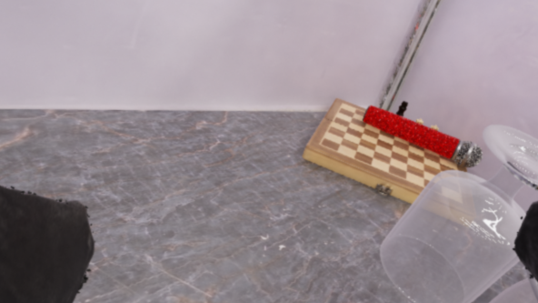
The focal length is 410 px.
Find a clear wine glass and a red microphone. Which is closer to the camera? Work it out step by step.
Clear wine glass: at (469, 218), depth ≈ 23.4 cm
Red microphone: at (377, 117), depth ≈ 82.0 cm
Comparison: 23.4 < 82.0
Closer: clear wine glass
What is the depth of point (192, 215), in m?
0.51
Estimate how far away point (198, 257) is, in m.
0.46
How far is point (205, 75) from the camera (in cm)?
76.2
